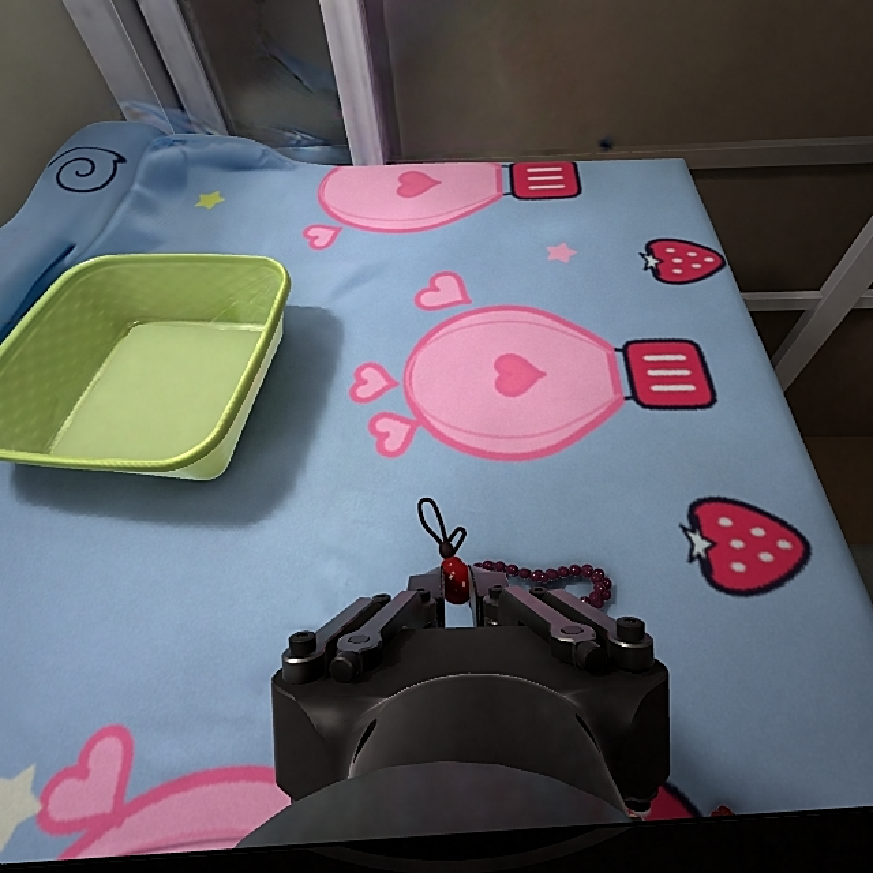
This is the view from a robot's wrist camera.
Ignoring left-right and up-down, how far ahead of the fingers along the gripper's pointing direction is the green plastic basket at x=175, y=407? 5.4 in
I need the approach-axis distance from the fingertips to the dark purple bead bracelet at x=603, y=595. 1.5 in
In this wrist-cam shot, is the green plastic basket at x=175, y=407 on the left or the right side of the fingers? left
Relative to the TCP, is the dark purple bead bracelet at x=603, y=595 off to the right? yes
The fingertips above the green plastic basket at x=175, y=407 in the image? no
